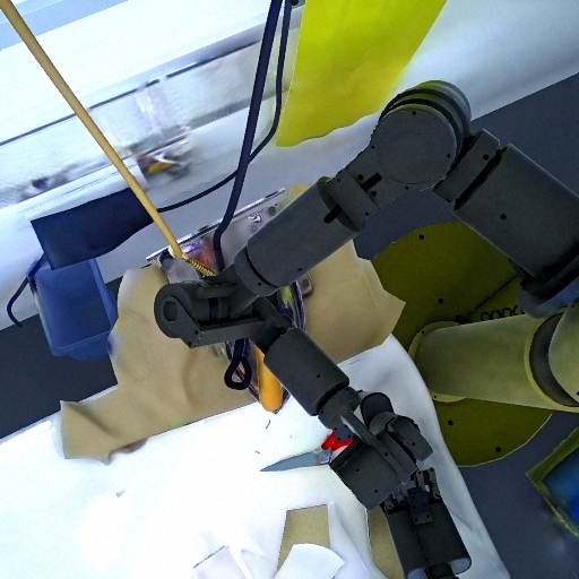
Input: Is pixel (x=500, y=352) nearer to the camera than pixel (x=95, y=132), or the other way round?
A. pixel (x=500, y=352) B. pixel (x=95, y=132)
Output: B. pixel (x=95, y=132)
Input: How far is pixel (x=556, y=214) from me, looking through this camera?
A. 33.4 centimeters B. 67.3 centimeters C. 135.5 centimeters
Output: B. 67.3 centimeters
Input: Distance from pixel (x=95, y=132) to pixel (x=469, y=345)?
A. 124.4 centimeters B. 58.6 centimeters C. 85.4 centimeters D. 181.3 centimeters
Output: C. 85.4 centimeters
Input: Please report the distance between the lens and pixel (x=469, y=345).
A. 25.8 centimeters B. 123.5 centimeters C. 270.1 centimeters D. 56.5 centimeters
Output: B. 123.5 centimeters
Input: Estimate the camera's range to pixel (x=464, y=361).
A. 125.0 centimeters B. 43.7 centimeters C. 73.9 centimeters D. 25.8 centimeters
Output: A. 125.0 centimeters
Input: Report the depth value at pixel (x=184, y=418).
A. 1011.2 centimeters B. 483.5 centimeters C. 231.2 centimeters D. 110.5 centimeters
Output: D. 110.5 centimeters
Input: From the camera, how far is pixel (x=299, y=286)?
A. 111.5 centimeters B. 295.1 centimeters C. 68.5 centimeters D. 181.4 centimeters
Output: A. 111.5 centimeters
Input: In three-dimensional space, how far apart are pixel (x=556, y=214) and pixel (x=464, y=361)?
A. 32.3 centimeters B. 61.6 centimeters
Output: B. 61.6 centimeters
